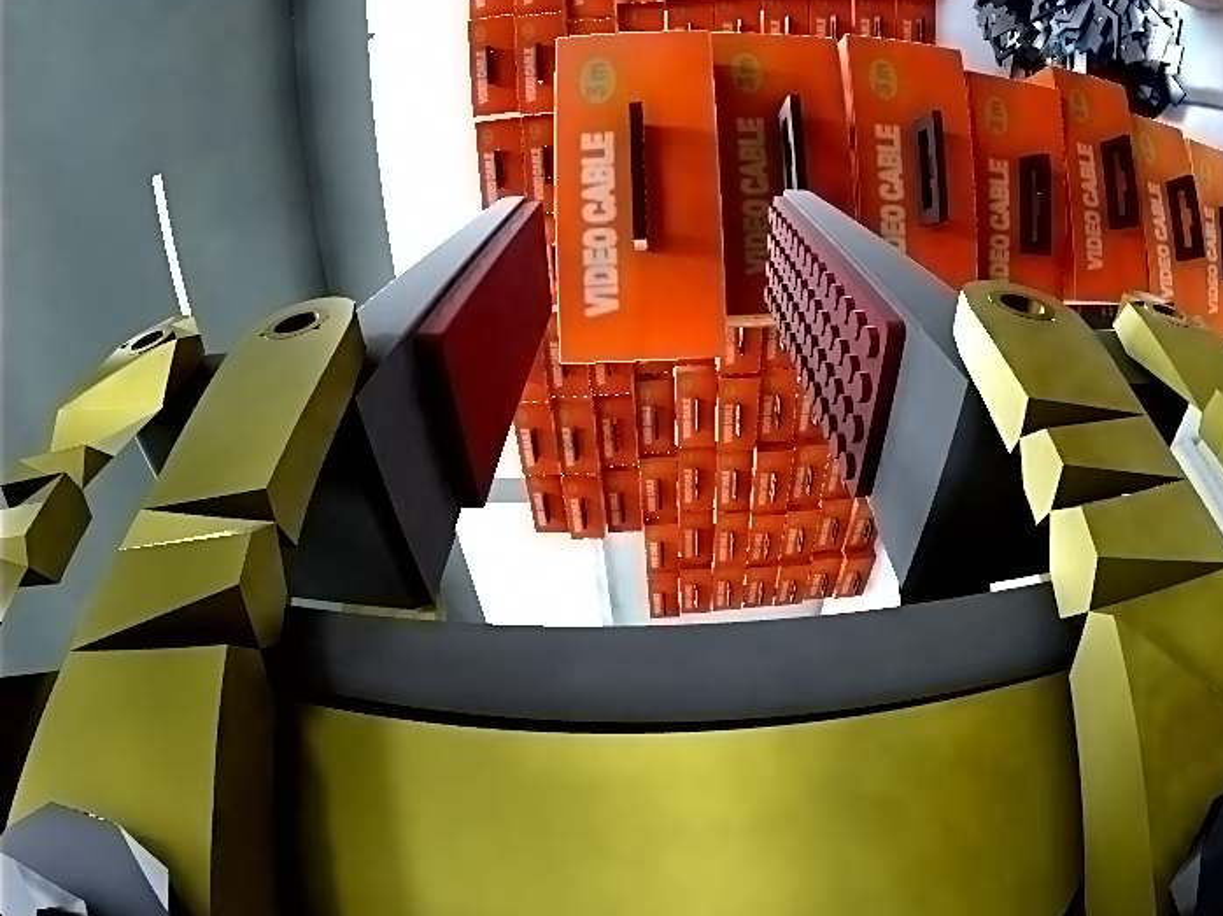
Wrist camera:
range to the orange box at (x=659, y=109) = 6.0 inches
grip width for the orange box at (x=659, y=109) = 1.8 inches
